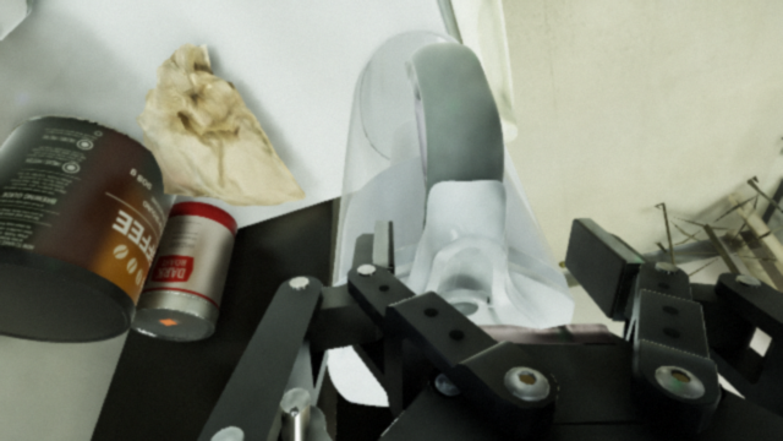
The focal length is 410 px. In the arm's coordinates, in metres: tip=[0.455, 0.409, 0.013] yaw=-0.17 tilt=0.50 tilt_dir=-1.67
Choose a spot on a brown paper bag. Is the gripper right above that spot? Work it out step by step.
Brown paper bag: pixel (234, 168)
Going straight down, the gripper lands at: (472, 211)
Offset right in the image ~ -0.172 m
Offset up in the image ~ -0.130 m (as if seen from straight overhead; perspective puts the point's pixel above the landing spot)
Image right, in the arm's axes = (cos(yaw), sin(yaw)) = (cos(-0.17), sin(-0.17)) = (0.986, -0.169)
Image up, in the arm's axes = (-sin(yaw), cos(yaw)) = (0.169, 0.986)
Move = offset right * image right + offset up * image up = -0.172 * (0.986, -0.169) + (-0.130) * (0.169, 0.986) = (-0.192, -0.099) m
Goal = tip + move = (0.455, 0.409) + (-0.192, -0.099) = (0.263, 0.310) m
Distance to move = sqrt((-0.192)**2 + (-0.099)**2) = 0.216 m
Lined up (within 0.02 m)? 0.216 >= 0.02, so no
